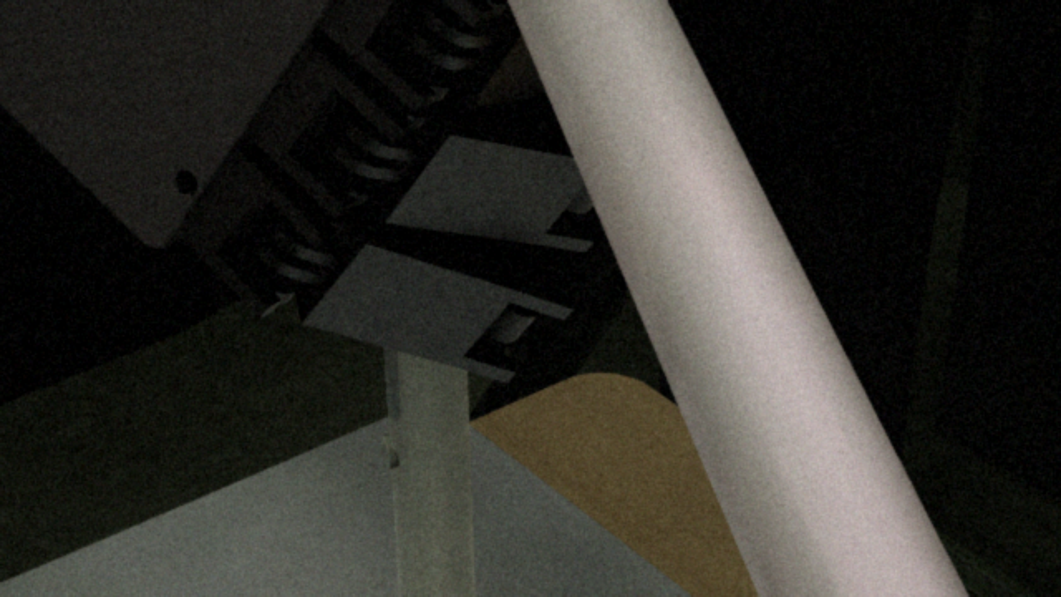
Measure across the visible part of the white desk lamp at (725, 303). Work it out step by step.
Real span ≈ 2.3 cm
Opposite edges: (651, 341), (800, 267)
Span in the image = √((800 - 651)² + (341 - 267)²) = 166 px
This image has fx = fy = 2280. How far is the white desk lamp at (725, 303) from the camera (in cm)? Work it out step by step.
Distance from the camera = focal length · real span / span in the image = 2280 · 2.3 / 166 = 31.6 cm
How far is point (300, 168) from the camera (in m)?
0.444
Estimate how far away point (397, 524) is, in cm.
63.1
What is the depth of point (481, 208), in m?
0.464
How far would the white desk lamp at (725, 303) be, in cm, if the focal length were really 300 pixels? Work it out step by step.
Distance from the camera = focal length · real span / span in the image = 300 · 2.3 / 166 = 4.2 cm
